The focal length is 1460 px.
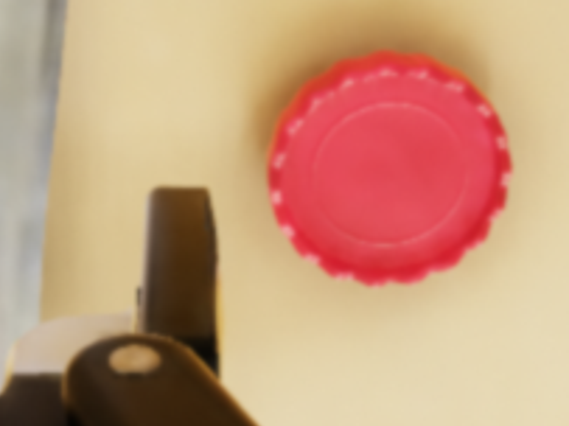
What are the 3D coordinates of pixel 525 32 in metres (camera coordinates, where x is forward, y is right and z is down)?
(0.190, 0.031, -0.024)

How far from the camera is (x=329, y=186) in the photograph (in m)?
0.19

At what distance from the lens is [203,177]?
0.643 feet

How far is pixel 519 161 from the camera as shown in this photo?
0.651 ft

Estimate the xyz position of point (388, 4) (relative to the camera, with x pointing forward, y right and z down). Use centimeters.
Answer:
(18.7, 1.3, -2.7)

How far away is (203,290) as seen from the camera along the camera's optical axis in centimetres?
13.9

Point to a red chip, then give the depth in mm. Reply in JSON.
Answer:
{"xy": [416, 127], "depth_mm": 190}

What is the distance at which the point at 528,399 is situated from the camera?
0.21m

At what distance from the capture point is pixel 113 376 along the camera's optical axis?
0.12 meters

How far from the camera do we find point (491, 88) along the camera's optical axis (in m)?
0.19

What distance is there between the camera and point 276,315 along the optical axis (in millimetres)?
206

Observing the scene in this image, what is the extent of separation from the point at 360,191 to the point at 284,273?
0.059ft
